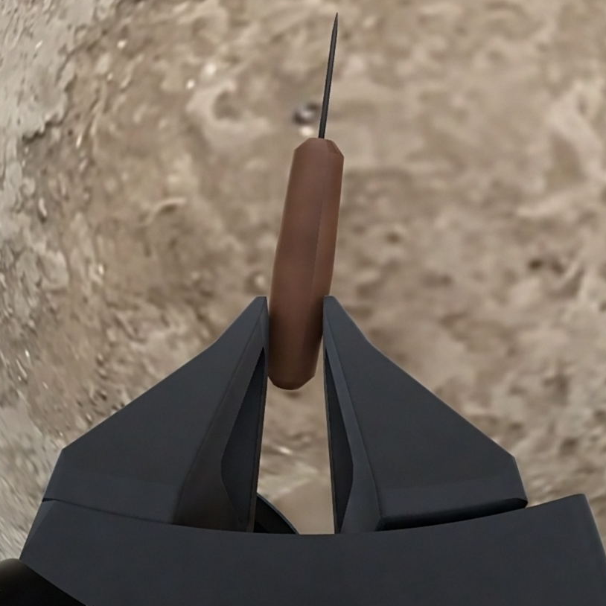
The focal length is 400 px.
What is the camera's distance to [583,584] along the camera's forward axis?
29mm

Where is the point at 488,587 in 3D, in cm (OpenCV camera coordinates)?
(2.0, 3.1, 3.3)

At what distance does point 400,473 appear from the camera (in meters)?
0.045

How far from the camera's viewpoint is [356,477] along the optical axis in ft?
0.188

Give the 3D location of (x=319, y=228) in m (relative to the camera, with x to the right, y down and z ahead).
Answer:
(0.004, -0.020, 0.107)

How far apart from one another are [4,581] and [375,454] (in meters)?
0.159

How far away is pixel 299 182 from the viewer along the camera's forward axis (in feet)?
0.346

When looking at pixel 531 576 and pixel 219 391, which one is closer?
pixel 531 576

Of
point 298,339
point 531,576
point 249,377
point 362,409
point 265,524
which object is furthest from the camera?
point 265,524

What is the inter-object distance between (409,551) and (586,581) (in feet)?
0.070

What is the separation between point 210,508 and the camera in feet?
0.178

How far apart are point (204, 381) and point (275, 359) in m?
0.052

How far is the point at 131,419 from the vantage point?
2.14 inches

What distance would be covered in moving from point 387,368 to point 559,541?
0.138 feet

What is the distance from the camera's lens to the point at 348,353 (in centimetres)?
7.7

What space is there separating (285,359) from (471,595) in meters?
0.088

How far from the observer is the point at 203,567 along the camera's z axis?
36 mm

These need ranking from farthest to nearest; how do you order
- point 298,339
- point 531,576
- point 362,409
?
point 298,339
point 362,409
point 531,576

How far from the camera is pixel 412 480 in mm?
43

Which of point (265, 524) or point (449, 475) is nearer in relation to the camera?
point (449, 475)

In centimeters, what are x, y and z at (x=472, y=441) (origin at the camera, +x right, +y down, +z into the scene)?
(2.3, 1.9, 4.9)

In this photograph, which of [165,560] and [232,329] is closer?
[165,560]
